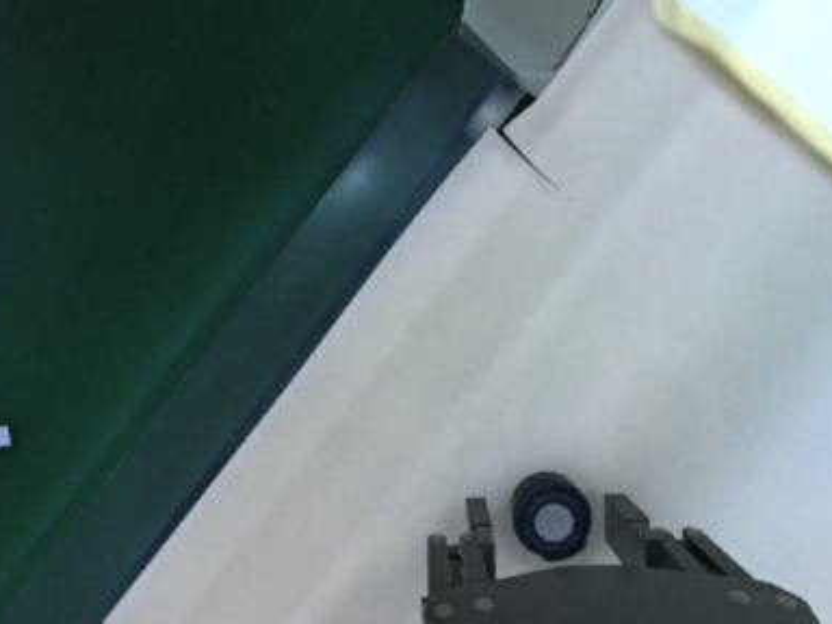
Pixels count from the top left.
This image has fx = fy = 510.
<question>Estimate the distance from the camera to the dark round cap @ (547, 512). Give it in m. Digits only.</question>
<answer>0.184</answer>
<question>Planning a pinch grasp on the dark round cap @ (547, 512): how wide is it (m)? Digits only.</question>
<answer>0.030</answer>
